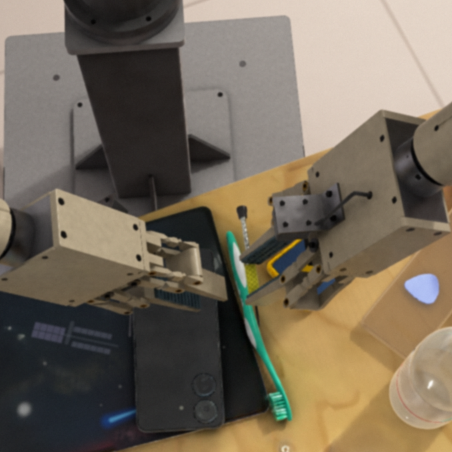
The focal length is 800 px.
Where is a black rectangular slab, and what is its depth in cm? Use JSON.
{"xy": [171, 363], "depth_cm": 73.8}
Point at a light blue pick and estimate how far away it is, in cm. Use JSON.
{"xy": [427, 282], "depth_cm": 76.1}
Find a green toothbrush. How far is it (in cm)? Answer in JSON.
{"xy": [281, 412], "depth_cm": 72.3}
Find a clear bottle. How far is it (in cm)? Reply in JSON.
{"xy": [435, 363], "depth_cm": 60.4}
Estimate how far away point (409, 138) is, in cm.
51.1
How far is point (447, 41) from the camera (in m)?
1.702
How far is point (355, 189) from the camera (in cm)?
52.6
